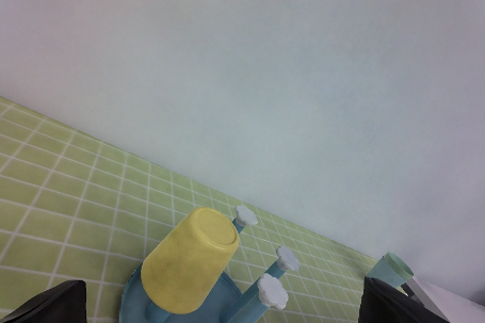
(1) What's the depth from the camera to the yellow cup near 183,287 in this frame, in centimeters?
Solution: approximately 24.0 centimeters
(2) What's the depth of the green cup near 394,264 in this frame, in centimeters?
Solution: approximately 65.9 centimeters
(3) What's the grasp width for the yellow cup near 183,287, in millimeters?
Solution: approximately 65 millimeters
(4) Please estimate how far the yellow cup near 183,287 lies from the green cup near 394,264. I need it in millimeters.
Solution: approximately 624 millimeters
